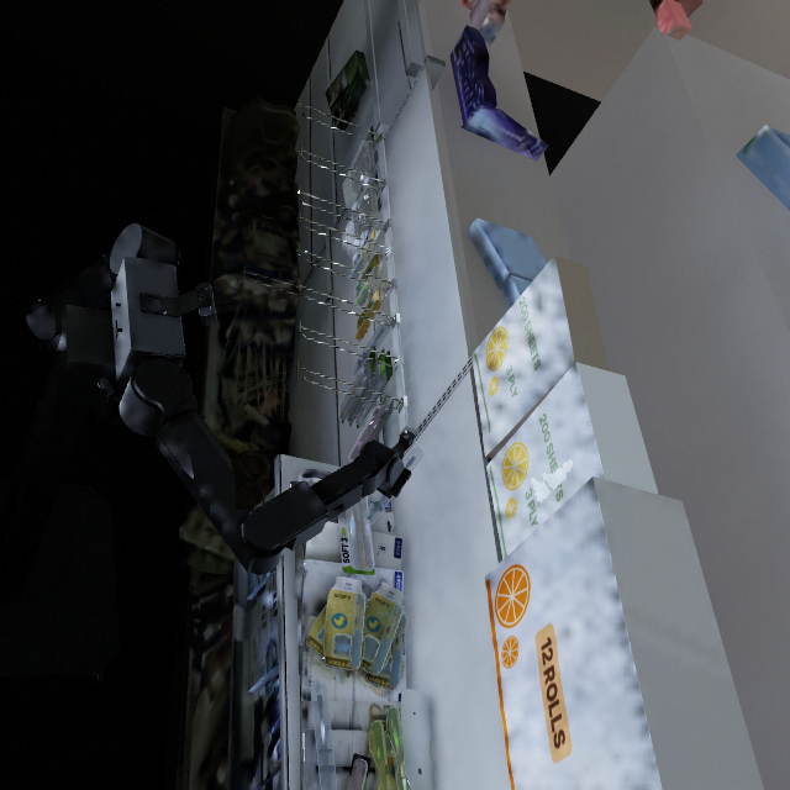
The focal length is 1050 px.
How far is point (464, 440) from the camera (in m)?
2.252
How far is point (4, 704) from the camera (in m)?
2.838
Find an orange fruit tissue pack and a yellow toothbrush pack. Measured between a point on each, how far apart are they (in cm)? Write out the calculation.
Orange fruit tissue pack: at (651, 679), depth ≈ 149.9 cm
Yellow toothbrush pack: at (338, 656), depth ≈ 212.9 cm
Difference across the image ≈ 49.6 cm
Depth difference = 212.9 - 149.9 = 63.0 cm
Straight-line distance = √(difference across the image² + depth difference²) = √(49.6² + 63.0²) = 80.2 cm
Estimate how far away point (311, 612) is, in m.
2.206
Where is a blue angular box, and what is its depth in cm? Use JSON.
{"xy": [504, 245], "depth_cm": 264.7}
